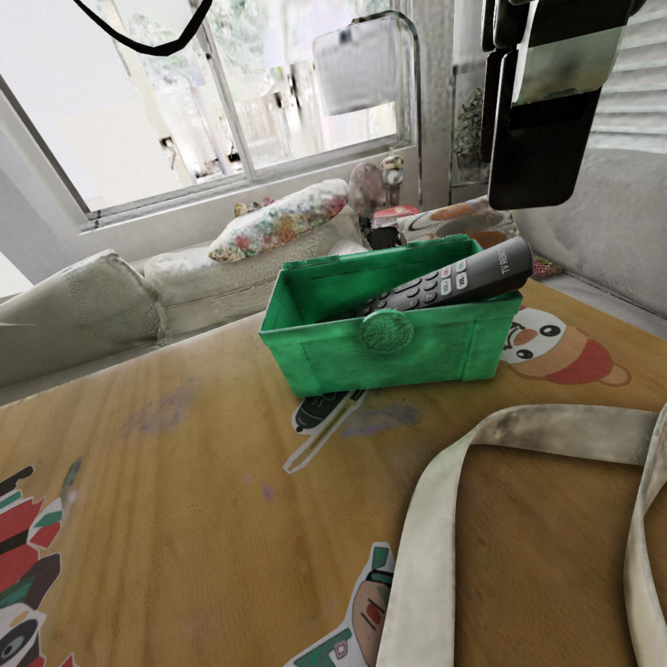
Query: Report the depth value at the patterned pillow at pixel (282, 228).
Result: 1.370 meters.
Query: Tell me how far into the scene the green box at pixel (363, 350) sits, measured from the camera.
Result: 0.182 meters.
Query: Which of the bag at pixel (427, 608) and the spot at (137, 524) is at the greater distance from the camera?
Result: The spot at (137, 524).
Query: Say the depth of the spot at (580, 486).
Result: 0.139 meters.
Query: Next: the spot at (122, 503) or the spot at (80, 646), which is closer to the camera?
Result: The spot at (80, 646).
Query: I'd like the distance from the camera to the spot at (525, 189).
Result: 0.090 meters.
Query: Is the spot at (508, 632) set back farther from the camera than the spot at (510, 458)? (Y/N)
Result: N.
